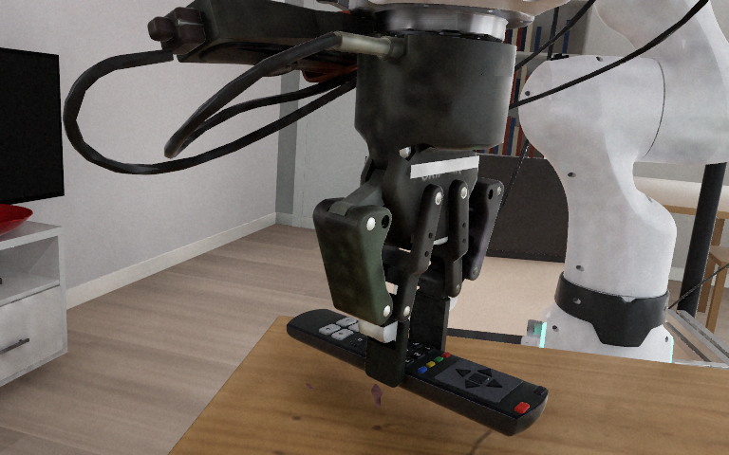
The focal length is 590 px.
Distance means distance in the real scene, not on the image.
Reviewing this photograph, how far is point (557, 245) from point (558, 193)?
0.14 m

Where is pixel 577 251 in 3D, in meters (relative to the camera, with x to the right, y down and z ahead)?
(0.236, 0.027, 0.651)

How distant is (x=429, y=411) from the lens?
31.8 centimetres

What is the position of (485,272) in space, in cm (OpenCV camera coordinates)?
(27.9, 10.4, 135.3)

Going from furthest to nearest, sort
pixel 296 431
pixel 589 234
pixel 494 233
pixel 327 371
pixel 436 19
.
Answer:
pixel 494 233
pixel 589 234
pixel 327 371
pixel 296 431
pixel 436 19

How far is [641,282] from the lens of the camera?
620mm

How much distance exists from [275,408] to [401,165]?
0.15m

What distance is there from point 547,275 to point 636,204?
781 mm

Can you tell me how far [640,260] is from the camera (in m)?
0.61

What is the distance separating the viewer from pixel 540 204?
1411 mm

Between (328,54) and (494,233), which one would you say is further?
(494,233)

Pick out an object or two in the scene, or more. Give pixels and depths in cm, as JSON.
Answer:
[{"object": "black remote control", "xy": [493, 408], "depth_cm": 27.2}]

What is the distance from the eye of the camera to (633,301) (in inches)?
24.46

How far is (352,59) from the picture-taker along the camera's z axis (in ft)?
1.11

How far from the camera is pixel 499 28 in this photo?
26.5 centimetres

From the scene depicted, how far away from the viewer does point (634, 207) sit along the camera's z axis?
60.4cm

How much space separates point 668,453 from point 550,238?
119.7 cm

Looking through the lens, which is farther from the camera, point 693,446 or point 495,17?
point 693,446
